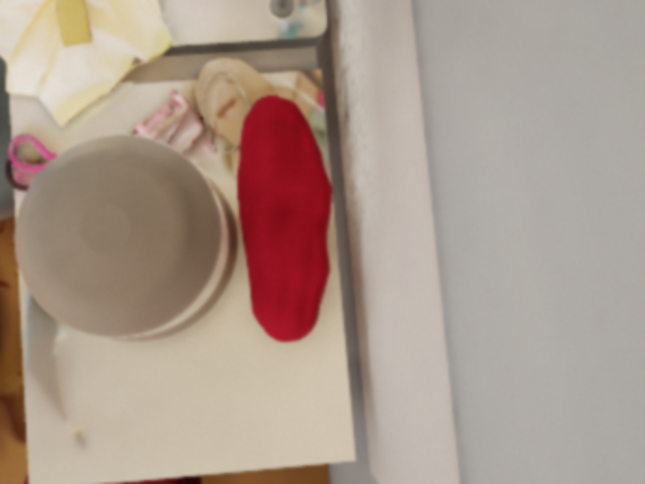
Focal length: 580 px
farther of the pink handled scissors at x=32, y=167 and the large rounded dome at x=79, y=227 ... the pink handled scissors
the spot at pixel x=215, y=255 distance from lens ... 72 centimeters
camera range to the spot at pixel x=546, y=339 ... 42 centimeters
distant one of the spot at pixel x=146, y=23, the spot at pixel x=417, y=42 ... the spot at pixel x=146, y=23
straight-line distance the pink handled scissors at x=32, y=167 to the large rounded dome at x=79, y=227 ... 31 centimeters
